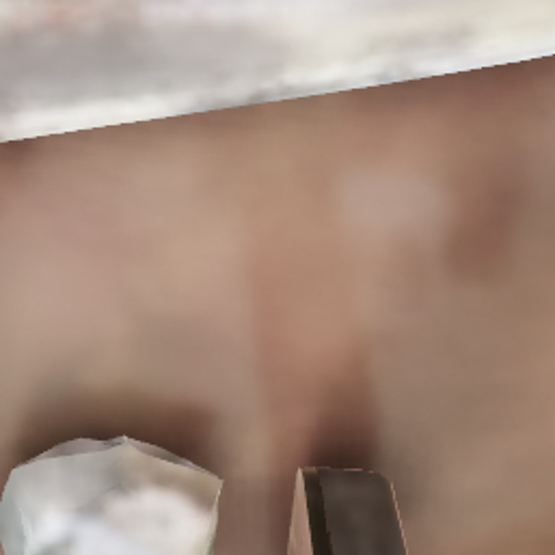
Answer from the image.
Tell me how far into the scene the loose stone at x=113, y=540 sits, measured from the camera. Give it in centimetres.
about 9.7 centimeters
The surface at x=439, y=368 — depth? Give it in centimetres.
about 9.8 centimeters
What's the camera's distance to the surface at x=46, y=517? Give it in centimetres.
about 9.6 centimeters
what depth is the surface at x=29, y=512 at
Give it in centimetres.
about 9.7 centimeters
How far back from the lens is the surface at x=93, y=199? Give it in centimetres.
about 8.4 centimeters
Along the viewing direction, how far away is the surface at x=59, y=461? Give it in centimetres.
about 9.6 centimeters
